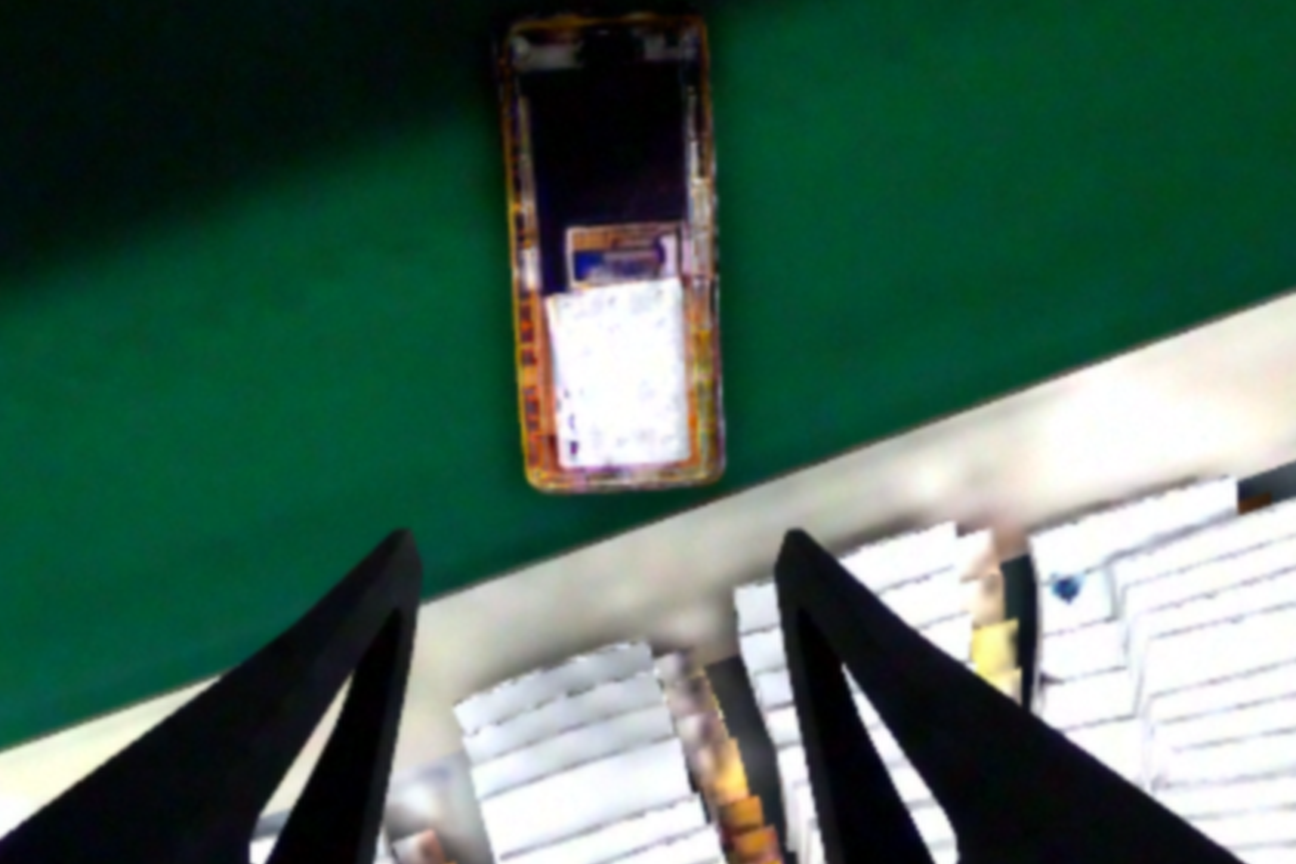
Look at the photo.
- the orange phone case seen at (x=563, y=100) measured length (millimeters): 125
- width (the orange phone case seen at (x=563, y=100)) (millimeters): 55
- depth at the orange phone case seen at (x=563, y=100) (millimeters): 154
